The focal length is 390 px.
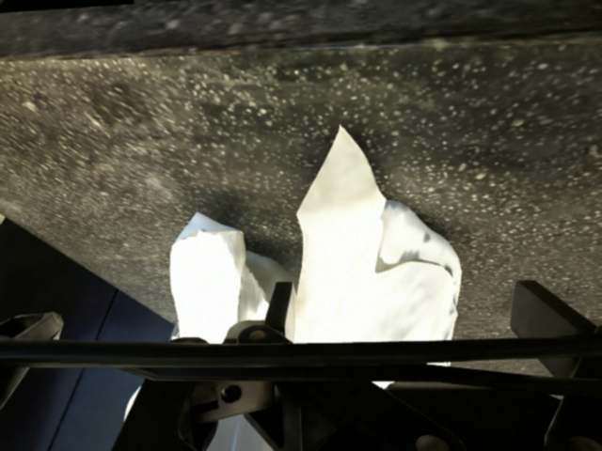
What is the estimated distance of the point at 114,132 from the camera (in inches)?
7.43

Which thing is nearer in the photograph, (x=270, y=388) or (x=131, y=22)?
(x=270, y=388)

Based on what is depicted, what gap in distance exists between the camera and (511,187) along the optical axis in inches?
6.80

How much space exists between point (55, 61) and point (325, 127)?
0.362ft

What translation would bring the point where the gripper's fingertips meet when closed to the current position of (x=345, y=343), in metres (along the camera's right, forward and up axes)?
(-0.033, -0.106, 0.009)

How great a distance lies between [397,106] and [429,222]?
8.4 cm

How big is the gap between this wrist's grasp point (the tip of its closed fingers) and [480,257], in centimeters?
9.4

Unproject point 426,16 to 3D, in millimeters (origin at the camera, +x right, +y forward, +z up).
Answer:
(41, 129, 69)

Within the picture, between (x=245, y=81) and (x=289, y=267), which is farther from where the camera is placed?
(x=289, y=267)

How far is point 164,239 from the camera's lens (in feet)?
0.966

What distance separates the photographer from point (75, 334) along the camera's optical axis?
2.597ft

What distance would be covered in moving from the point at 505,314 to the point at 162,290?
331mm

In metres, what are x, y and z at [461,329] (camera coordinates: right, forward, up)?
(0.146, 0.356, -0.095)

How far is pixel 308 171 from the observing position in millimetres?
189

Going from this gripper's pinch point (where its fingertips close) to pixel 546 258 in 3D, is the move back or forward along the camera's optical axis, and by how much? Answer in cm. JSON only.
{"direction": "forward", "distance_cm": 5.3}

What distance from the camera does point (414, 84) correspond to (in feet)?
0.442

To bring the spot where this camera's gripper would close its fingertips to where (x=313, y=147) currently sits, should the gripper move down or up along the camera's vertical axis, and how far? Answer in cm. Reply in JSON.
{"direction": "up", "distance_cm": 6.3}

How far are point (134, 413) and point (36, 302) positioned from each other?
3.098 feet

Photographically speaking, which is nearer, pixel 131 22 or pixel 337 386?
pixel 337 386

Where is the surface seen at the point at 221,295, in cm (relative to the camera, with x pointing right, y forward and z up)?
(-4.0, 19.8, -3.6)

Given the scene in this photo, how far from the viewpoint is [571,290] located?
25.0cm

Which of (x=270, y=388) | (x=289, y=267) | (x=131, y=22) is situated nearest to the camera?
(x=270, y=388)

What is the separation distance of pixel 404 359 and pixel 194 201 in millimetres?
195

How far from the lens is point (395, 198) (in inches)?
7.71

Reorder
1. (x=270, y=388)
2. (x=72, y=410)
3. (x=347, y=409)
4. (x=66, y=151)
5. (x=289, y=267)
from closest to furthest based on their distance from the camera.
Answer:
(x=347, y=409), (x=270, y=388), (x=66, y=151), (x=289, y=267), (x=72, y=410)

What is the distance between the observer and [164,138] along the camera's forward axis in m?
0.186

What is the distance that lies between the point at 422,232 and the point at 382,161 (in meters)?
0.047
